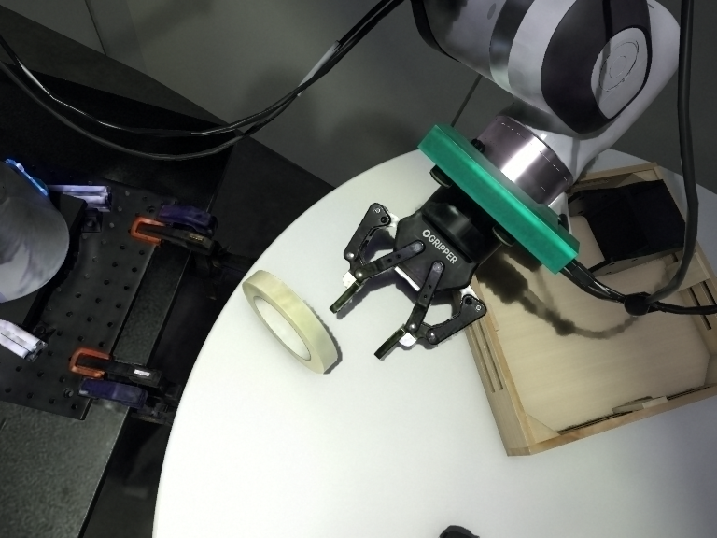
Q1. Checking: how far is the cream tape roll at pixel column 271, row 297 from my camera right now, in centimeters? Roughly is fine. Leave out the unit.
A1. 44

Q2. Is point column 209, row 119 more remote from the camera than the black bracket at pixel column 637, row 225?
A2. yep

Q3. Which is closer: point column 118, row 112, point column 598, row 178?
A3. point column 598, row 178

Q4. By how much does the camera's distance to point column 305, row 52 exceed its distance to point column 94, row 362, in centimeters? Roughly is fine. Leave out the unit.
A4. 77

Q5. Judge whether point column 536, row 294 lies more than 40 cm away from the camera.
A5. yep

Q6. I need the actual distance from point column 209, row 119 to point column 305, row 52, not the on-screen one. (in centimeters) Roughly is fine. Leave out the unit.
A6. 64

Q7. In the actual world, the cream tape roll at pixel column 271, row 297 is how far from the black bracket at pixel column 637, row 225, in centimeters? Roughly is fine. Leave out the unit.
A7. 43

Q8. Say how far point column 94, row 362 is from point column 598, row 178. (in centimeters) Roughly is fine. Leave out the unit.
A8. 64

